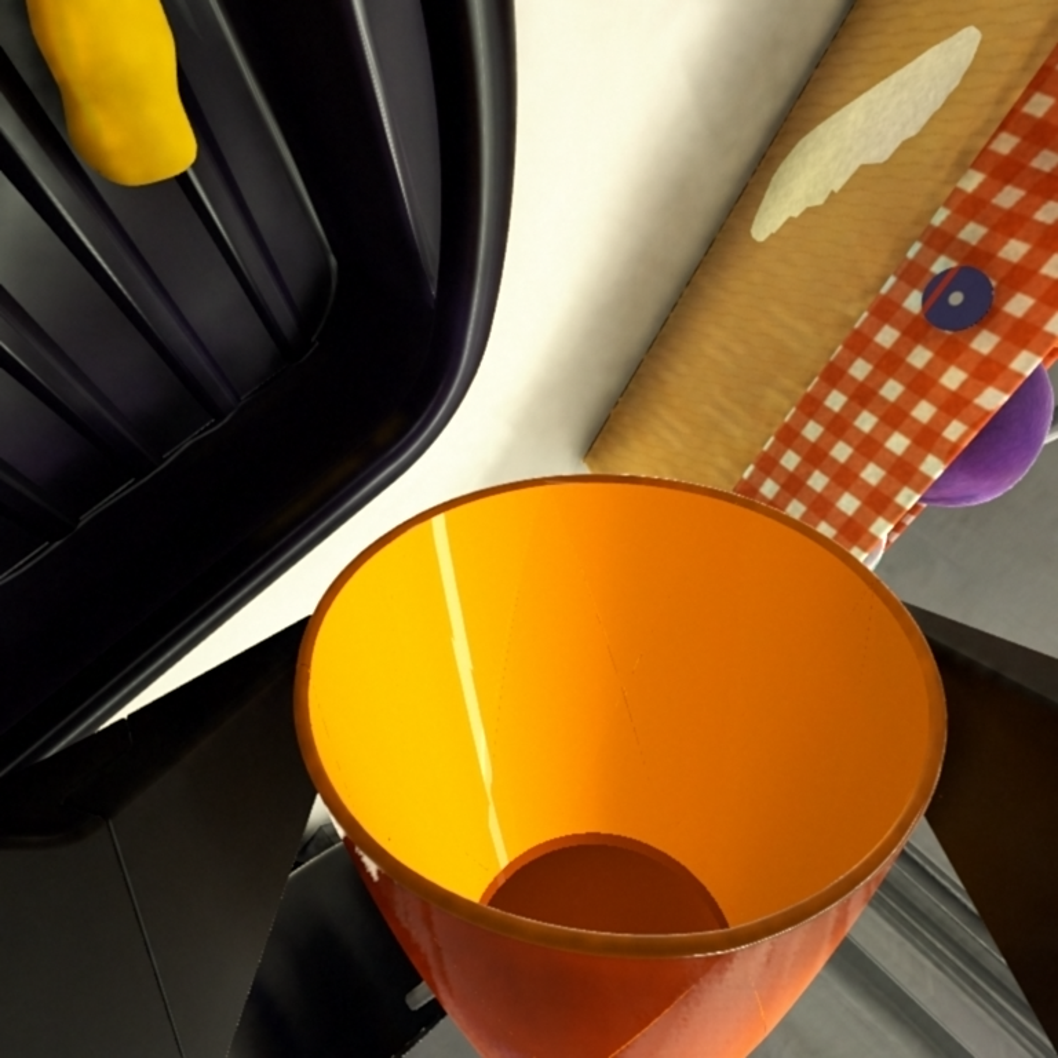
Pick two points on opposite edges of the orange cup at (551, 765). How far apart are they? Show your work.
Actual size ≈ 6.6 cm
Edge pixels: (305, 765), (940, 765)
Apparent size = 940 − 305 = 635 px
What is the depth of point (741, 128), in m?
0.214
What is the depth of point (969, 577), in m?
1.037
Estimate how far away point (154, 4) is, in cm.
8.1
